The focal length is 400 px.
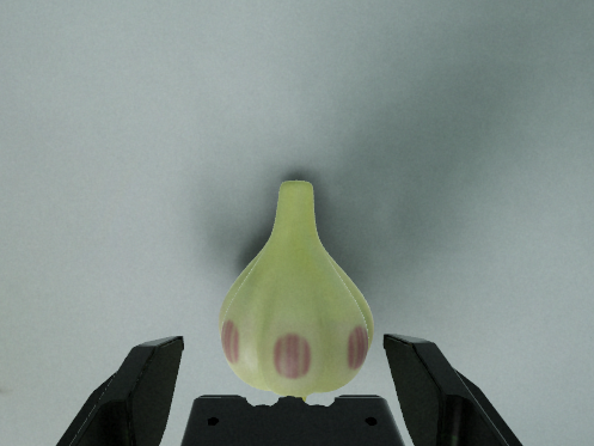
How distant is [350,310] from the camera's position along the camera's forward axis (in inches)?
5.55

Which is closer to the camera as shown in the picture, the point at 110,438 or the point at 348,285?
the point at 110,438

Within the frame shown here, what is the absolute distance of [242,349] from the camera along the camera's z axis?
0.445 feet

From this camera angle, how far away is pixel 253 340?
0.443ft

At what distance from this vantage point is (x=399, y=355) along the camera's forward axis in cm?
13.5

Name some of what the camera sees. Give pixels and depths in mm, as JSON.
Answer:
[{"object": "yellow-green garlic bulb", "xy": [312, 318], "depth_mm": 134}]

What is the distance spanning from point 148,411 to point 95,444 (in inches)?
0.81

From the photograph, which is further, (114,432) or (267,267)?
(267,267)

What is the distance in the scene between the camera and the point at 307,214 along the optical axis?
15.1cm

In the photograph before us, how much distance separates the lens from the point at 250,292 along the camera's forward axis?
0.466 feet

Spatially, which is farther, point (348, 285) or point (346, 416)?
point (348, 285)

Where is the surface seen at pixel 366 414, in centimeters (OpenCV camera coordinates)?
(1.2, 3.2, 6.9)

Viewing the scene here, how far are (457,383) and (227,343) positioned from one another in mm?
73

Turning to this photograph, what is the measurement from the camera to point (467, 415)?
101mm

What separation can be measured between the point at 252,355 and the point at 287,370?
0.013 metres

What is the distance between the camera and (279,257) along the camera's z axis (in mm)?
147

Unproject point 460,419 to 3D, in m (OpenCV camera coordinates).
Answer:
(0.040, 0.048, 0.102)

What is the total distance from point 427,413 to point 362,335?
3.4 centimetres
